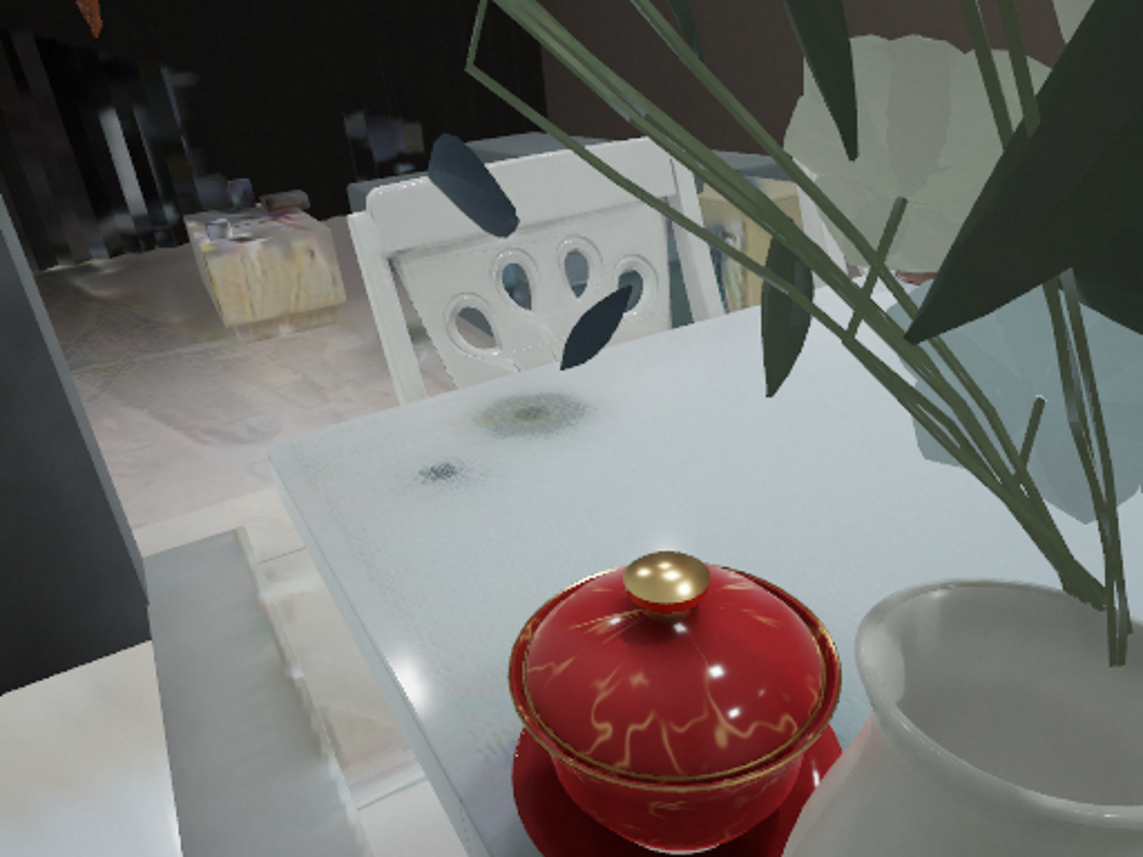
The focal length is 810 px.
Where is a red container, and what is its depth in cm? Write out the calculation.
Position in the image: (646, 695)
Endpoints: (549, 613), (799, 738)
Size in pixels = √((799 − 549)² + (738 − 613)²) = 280 px
Actual size ≈ 9.0 cm
Depth = focal length × actual size / size in pixels = 810 × 9.0 / 280 = 26.0 cm
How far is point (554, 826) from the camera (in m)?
0.280
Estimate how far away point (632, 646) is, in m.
0.254
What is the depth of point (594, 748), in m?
0.239
